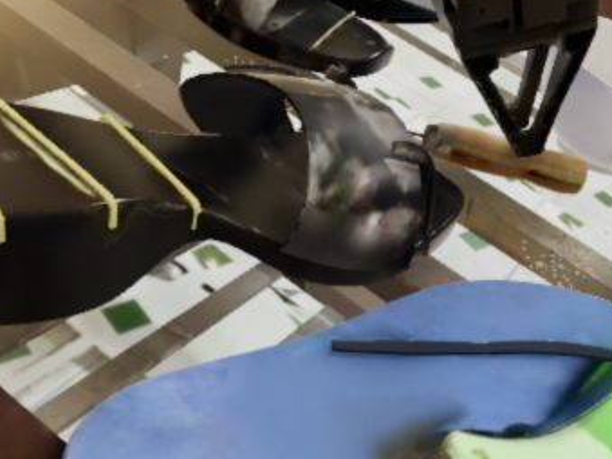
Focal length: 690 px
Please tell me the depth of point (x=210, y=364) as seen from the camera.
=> roughly 226 mm
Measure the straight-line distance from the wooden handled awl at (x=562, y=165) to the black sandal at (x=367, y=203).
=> roughly 166 mm
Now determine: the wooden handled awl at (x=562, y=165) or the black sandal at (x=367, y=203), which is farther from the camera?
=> the wooden handled awl
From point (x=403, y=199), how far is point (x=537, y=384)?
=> roughly 87 mm
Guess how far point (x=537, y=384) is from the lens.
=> roughly 251 mm
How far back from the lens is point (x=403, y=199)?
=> roughly 263 mm
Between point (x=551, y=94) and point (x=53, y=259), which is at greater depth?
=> point (x=551, y=94)
